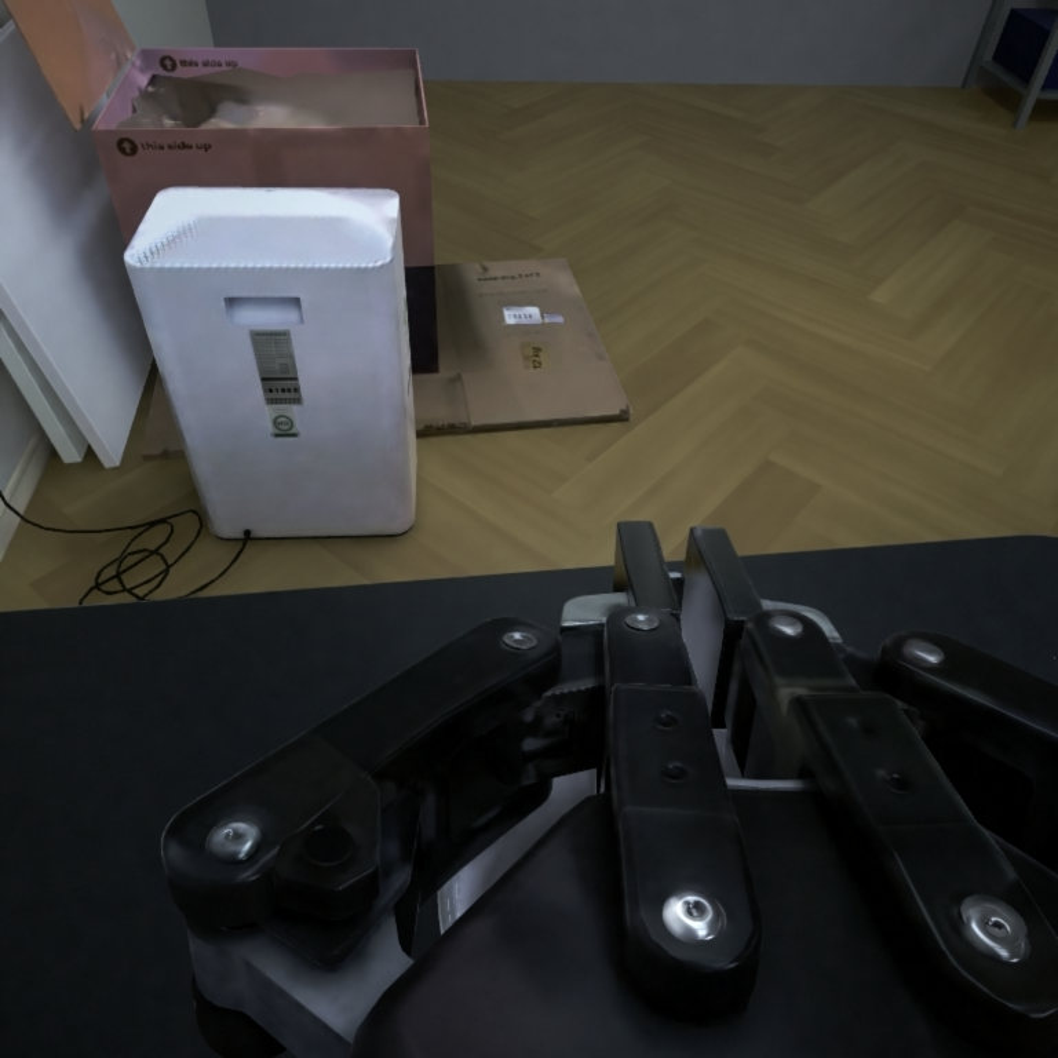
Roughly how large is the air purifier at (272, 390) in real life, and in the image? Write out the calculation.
Actual size ≈ 54.4 cm
Opposite edges: (259, 187), (283, 539)
Apparent size = √((283 − 259)² + (539 − 187)²) = 353 px
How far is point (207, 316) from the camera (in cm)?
113.4
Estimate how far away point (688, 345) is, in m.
1.91
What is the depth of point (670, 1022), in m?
0.07
